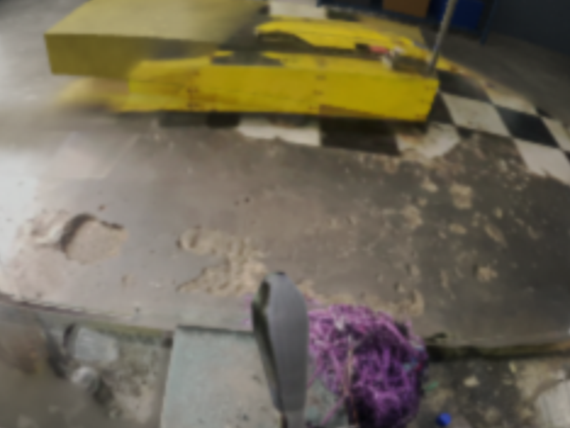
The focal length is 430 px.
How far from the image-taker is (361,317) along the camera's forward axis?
0.801 metres

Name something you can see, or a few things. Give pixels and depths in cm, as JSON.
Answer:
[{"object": "clear plastic cup", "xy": [101, 344], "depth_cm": 84.5}, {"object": "grey metal lever", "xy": [281, 365], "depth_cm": 14.9}]

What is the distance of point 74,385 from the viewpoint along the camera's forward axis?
32.35 inches

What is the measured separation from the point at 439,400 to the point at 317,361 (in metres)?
0.364

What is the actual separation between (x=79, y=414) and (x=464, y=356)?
89.9cm

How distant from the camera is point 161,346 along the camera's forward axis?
919 millimetres

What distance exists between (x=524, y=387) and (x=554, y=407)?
0.568ft

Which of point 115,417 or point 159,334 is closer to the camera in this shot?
point 115,417

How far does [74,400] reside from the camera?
2.620ft

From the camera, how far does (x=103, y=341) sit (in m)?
0.851

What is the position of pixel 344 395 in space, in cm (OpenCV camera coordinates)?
(11.0, 33.4, 74.3)

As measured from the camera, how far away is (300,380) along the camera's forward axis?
0.510ft

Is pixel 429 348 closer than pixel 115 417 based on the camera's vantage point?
No

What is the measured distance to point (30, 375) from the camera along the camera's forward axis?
815 mm

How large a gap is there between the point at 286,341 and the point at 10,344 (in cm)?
100.5

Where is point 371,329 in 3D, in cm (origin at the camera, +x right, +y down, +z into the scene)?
(16.6, 22.2, 80.0)

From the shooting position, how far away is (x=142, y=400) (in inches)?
32.56
